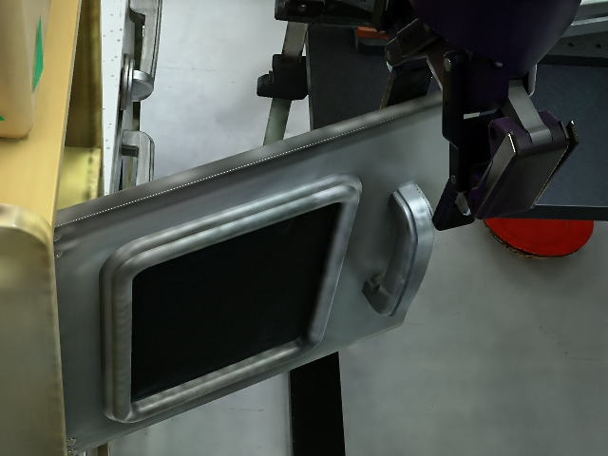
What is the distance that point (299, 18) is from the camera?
1.022 metres

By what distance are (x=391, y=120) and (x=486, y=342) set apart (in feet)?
3.787

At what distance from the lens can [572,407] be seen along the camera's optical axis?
1.682 meters

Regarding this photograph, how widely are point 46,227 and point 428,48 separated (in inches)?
7.57

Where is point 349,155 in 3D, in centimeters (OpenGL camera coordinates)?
(2.3, 3.7, -62.0)

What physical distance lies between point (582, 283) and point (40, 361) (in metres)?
1.329

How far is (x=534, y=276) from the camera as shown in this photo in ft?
5.921

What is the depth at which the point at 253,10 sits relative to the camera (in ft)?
6.750

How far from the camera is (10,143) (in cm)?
55.5

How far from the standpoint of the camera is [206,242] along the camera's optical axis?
23.67 inches

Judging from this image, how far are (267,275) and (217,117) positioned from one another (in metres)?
1.254

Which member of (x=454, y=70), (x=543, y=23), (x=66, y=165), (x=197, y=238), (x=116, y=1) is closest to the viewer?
(x=543, y=23)

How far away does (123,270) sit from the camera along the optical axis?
23.15 inches

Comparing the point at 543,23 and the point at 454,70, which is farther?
the point at 454,70

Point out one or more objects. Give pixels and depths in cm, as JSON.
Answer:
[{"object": "oven knob", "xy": [139, 87], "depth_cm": 124.1}]

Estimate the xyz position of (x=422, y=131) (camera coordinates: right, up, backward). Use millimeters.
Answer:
(62, 50, -636)

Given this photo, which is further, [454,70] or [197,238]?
[197,238]

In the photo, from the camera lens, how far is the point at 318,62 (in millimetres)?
1027
